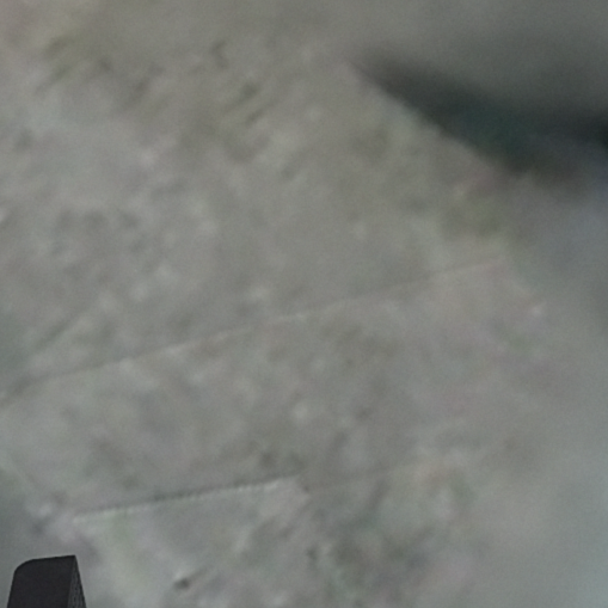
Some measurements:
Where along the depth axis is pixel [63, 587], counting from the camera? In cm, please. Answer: Around 16.7 cm
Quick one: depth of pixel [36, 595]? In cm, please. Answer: Around 16.6 cm
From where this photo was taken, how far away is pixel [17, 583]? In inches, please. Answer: Around 6.6 in
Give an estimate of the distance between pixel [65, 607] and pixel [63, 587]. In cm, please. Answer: Around 0.4 cm
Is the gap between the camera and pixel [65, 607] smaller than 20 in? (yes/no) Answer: Yes
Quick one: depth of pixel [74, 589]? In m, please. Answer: Around 0.168 m
